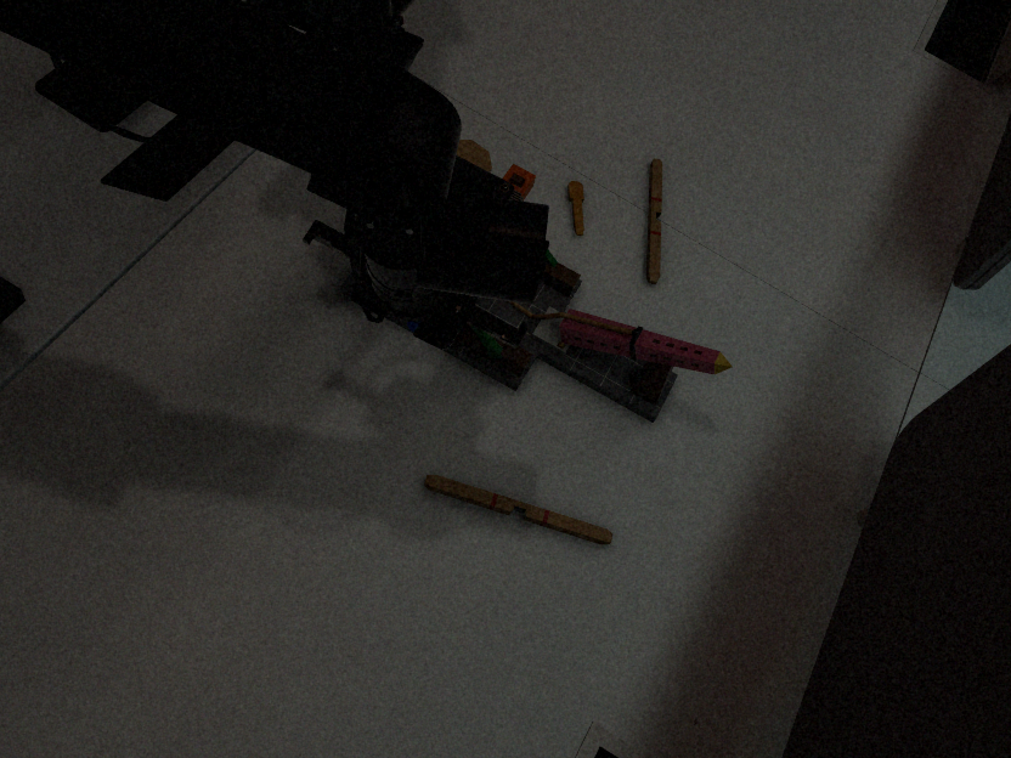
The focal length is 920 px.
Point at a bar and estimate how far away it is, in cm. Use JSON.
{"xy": [594, 533], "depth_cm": 79.9}
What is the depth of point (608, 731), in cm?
73.2
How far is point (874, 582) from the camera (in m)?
0.76
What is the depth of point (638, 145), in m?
1.05
